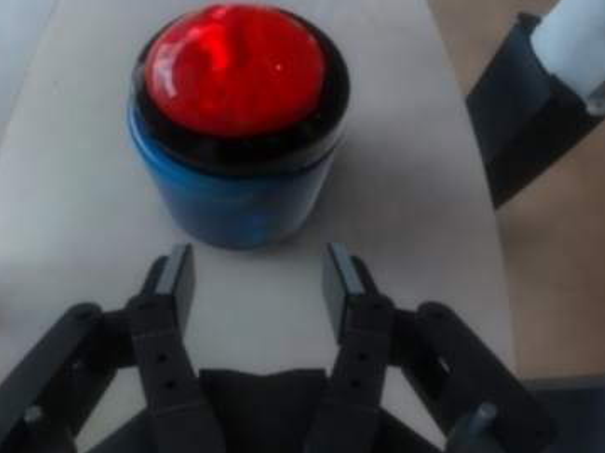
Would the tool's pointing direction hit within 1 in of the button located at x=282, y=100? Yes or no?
No

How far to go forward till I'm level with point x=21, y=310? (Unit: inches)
2.0 in along the approach axis.

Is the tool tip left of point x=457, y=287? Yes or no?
Yes

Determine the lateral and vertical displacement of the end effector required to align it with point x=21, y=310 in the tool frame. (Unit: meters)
Move 0.156 m to the left and 0.067 m down.

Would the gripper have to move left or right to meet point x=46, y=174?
left

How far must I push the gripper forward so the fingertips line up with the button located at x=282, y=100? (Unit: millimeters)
22 mm more.

